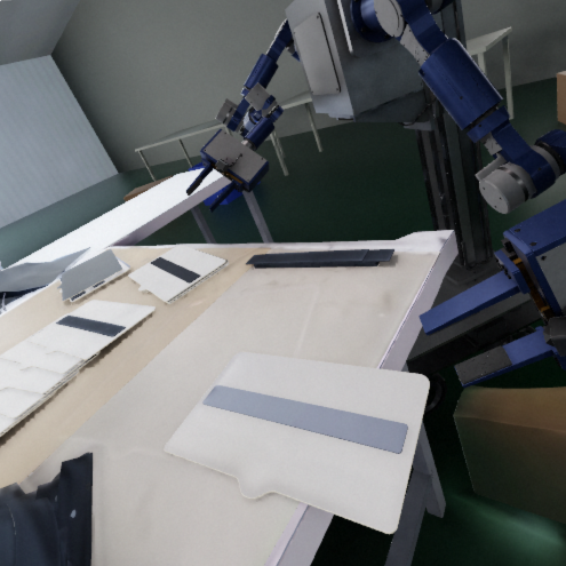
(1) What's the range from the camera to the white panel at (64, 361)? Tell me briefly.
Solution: The white panel at (64, 361) is at a depth of 71.0 centimetres.
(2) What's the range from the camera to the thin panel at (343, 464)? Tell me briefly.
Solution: The thin panel at (343, 464) is at a depth of 36.2 centimetres.
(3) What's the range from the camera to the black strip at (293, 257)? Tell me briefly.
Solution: The black strip at (293, 257) is at a depth of 73.1 centimetres.
